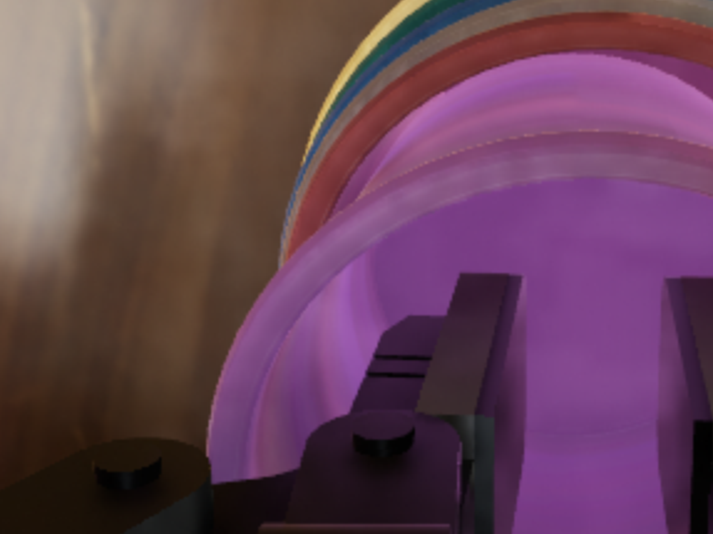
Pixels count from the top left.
Prompt: Point (513, 319) is how far from the camera (cm)?
Response: 14.4

Prompt: How far is point (344, 336) from me, looking through this camera (cm)?
Response: 17.1

Prompt: Estimate the real-world distance between point (40, 418) and the grey cup near (694, 6). Report lengths in cm.
Response: 14.6

Prompt: Could you estimate how far the grey cup near (694, 6) is from the camera (cm)?
Response: 15.0

Prompt: What depth would a depth sensor at the camera report for point (274, 137) (cm)?
Response: 22.9

Prompt: Say the depth of point (40, 418). Report lengths in cm.
Response: 25.6

